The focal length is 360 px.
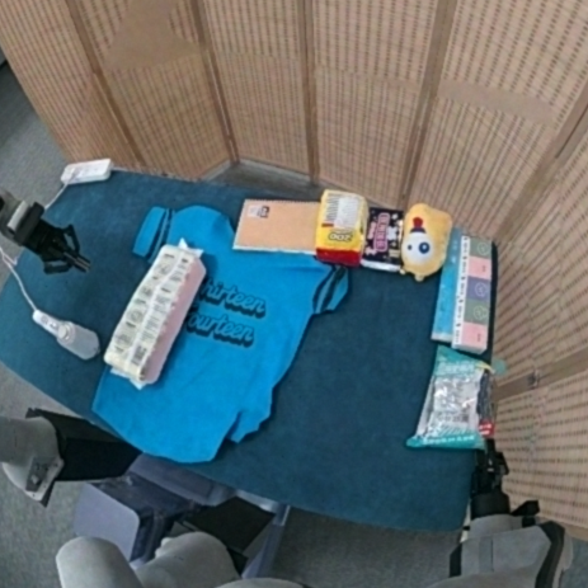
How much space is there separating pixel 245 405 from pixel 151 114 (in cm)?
136.7

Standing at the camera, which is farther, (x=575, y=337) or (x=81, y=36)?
(x=81, y=36)

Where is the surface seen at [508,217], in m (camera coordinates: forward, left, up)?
(1.010, -0.691, 0.238)

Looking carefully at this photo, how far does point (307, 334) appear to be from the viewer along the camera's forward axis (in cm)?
78.9

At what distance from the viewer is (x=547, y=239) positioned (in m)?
0.84

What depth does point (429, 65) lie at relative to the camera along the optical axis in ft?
3.08

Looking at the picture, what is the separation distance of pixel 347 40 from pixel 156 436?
51.96 inches

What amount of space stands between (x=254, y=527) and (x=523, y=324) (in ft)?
3.43

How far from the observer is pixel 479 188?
1.08 m

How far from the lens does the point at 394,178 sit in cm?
152.5

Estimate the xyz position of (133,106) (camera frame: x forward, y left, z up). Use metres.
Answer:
(1.336, 0.726, 0.787)

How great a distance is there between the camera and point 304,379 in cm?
75.2

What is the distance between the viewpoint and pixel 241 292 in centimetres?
84.1

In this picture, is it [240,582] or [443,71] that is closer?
[240,582]

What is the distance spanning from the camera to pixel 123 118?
4.423ft

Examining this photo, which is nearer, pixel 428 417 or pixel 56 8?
pixel 428 417

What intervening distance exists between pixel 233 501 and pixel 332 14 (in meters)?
1.59
